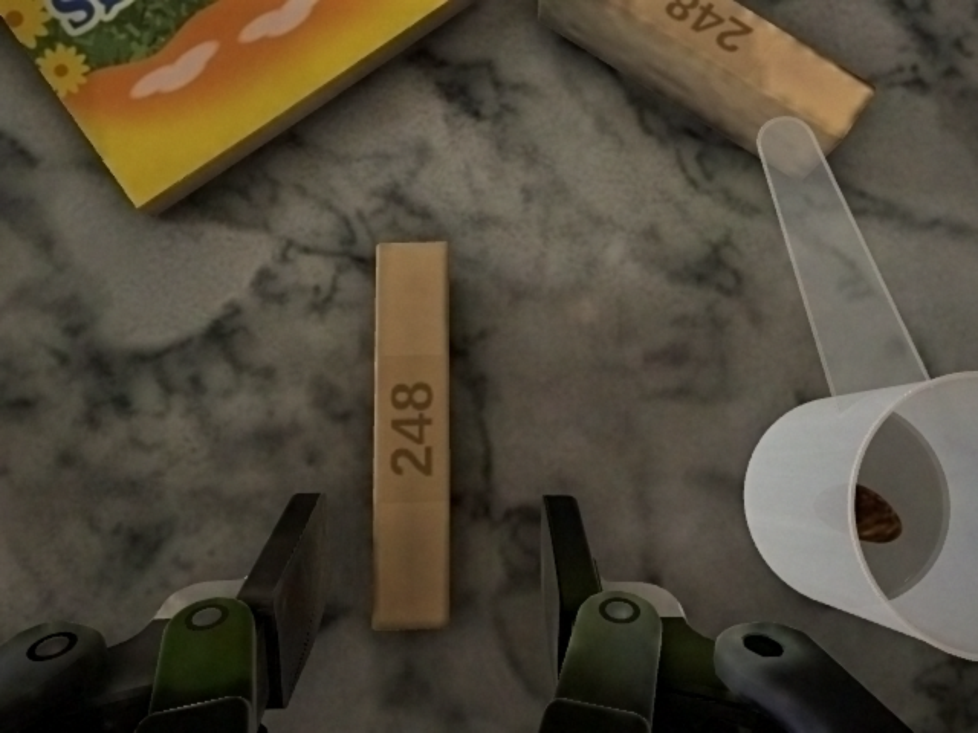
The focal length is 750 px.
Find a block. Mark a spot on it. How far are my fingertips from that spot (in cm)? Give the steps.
Where the fingertips would meet: pixel (438, 529), depth ≈ 15.2 cm
Block: pixel (422, 500), depth ≈ 14.4 cm
Ahead = object depth - fingertip depth = 14.4 - 15.2 = -0.8 cm
Right of the fingertips ≈ -0.3 cm
Down from the fingertips ≈ -0.8 cm
Total distance = √(ahead² + right² + down²) = √((-0.8)² + (-0.3)² + (-0.8)²) = 1.2 cm
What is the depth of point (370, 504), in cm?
16.9
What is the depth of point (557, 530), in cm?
13.1
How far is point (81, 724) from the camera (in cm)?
9.6
